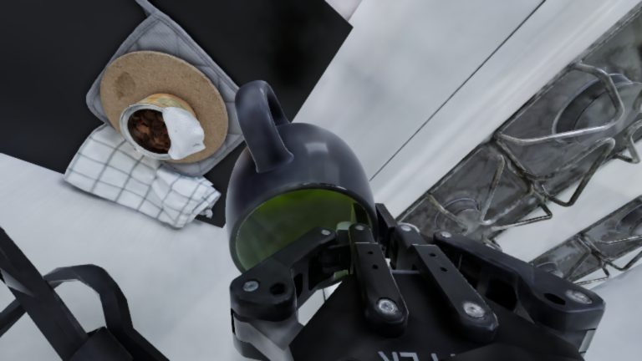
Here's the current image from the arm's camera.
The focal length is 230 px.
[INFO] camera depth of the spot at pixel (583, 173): 38.6 cm.
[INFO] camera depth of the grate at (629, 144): 31.4 cm.
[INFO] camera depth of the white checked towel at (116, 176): 43.4 cm.
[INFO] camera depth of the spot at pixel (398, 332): 6.4 cm.
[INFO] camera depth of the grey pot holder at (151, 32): 32.7 cm.
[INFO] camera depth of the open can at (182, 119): 32.9 cm.
